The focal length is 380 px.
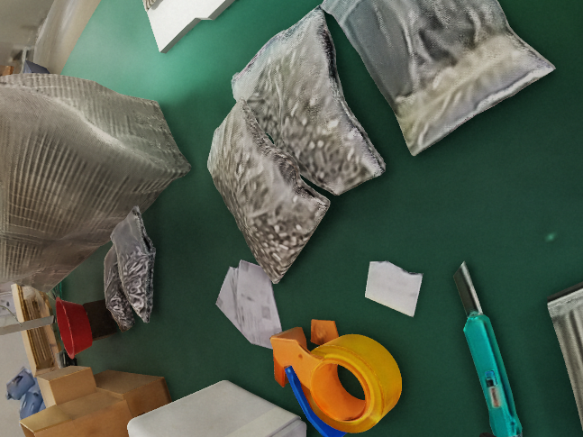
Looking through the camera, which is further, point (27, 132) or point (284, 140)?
point (27, 132)

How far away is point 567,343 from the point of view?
0.786ft

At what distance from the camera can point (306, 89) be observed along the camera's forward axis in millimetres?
394

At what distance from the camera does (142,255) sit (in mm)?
659

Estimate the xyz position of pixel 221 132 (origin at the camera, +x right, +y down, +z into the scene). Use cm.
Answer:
(-9.0, -10.8, 46.5)

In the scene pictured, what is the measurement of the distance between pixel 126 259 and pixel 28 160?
0.262 metres

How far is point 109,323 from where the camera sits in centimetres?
84.7

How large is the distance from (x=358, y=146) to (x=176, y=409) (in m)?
0.415

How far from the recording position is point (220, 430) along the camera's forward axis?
420mm

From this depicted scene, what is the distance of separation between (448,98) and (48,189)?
592mm

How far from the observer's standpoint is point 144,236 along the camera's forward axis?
643mm

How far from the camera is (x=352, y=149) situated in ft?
1.229

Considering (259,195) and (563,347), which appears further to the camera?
(259,195)

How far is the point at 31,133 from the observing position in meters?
0.471

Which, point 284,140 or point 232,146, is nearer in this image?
point 284,140

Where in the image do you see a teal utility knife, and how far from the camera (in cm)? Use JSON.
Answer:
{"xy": [501, 396], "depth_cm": 28.6}

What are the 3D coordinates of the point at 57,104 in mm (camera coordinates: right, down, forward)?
(-342, -170, 461)

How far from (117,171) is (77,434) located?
469mm
